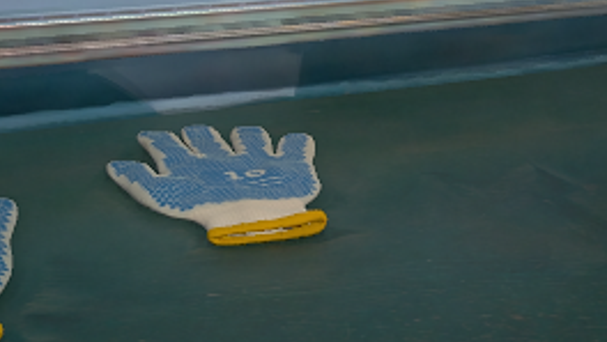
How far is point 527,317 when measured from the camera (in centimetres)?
61.7

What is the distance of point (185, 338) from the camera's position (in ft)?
1.956

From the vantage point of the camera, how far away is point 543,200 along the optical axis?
30.79 inches

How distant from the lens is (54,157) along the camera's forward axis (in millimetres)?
851

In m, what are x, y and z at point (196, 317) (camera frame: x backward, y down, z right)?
(-0.618, 0.076, -0.054)

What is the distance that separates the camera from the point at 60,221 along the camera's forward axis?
2.428 feet

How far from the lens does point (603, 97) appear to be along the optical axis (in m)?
1.023

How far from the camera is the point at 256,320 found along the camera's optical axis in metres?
0.615

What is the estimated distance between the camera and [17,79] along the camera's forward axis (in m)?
0.900

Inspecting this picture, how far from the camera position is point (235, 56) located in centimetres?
97.3
